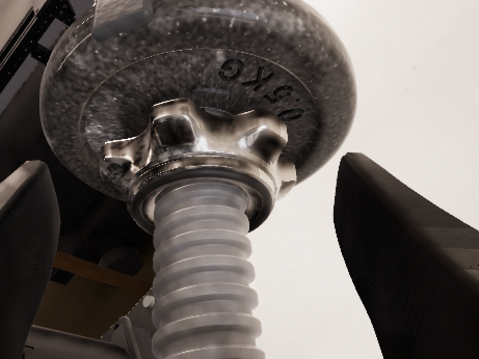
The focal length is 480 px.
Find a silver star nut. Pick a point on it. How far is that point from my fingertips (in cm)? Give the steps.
Where the fingertips would meet: at (194, 188), depth: about 12.4 cm
Silver star nut: at (240, 145), depth: about 11.7 cm
Ahead = object depth - fingertip depth = 11.7 - 12.4 = -0.7 cm
Right of the fingertips: about 1.1 cm
Down from the fingertips: about -1.1 cm
Straight-line distance = sqrt(ahead^2 + right^2 + down^2) = sqrt((-0.7)^2 + 1.1^2 + (-1.1)^2) = 1.7 cm
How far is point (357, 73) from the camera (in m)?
0.344
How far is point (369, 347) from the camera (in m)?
0.257
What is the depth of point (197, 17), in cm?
10.9
